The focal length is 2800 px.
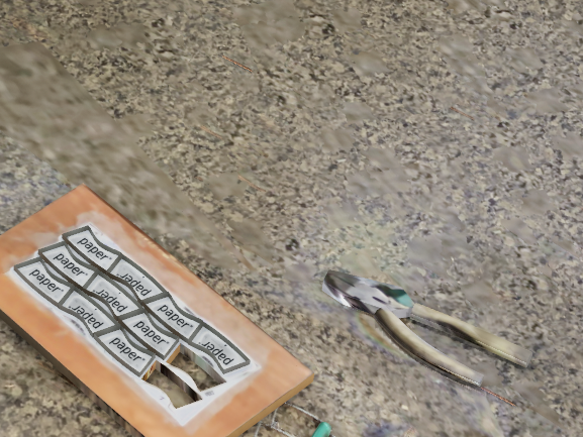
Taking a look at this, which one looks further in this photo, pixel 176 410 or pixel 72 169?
pixel 72 169

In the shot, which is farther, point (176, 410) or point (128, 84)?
point (128, 84)

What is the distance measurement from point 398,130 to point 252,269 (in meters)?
0.229

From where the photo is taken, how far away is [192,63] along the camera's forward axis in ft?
8.716

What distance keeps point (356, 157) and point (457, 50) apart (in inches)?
7.13

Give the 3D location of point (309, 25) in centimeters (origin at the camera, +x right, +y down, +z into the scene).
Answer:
(1.8, -18.6, 270.5)

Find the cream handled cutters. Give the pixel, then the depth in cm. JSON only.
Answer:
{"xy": [353, 289], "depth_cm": 246.5}

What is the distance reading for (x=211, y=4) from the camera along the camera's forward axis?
271.3cm

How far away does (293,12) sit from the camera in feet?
8.910

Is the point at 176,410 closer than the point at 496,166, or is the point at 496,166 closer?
the point at 176,410

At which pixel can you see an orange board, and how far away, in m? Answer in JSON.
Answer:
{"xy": [116, 301], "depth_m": 2.432}

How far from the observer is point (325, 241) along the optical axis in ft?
8.258

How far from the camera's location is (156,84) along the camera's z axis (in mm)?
2633

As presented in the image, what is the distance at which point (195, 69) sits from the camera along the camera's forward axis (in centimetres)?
265.1

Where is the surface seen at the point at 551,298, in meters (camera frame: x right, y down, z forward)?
(0.231, 0.071, 2.495)

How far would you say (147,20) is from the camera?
269.0cm

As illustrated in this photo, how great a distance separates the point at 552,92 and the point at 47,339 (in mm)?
579

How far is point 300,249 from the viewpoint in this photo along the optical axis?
8.228 ft

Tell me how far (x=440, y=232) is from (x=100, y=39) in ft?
1.272
